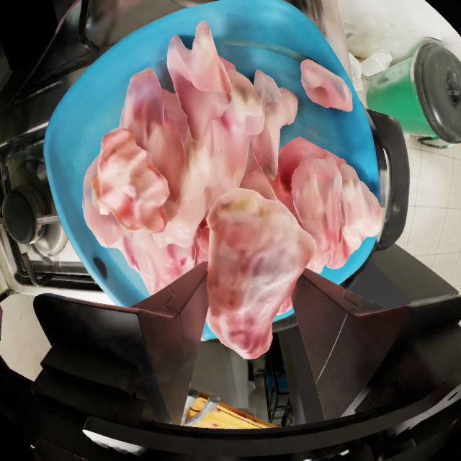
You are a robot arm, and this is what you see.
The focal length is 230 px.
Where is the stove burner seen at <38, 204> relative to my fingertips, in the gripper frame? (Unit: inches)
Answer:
left: 8.9, up: 0.7, forward: 3.8
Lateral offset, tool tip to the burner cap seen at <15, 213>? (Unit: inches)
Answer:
left: 10.0
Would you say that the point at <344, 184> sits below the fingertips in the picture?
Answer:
no
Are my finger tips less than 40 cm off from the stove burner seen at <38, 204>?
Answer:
yes
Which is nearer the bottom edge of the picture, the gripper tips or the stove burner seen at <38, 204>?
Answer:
the gripper tips
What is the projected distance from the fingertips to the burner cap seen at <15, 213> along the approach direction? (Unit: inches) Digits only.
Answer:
3.1
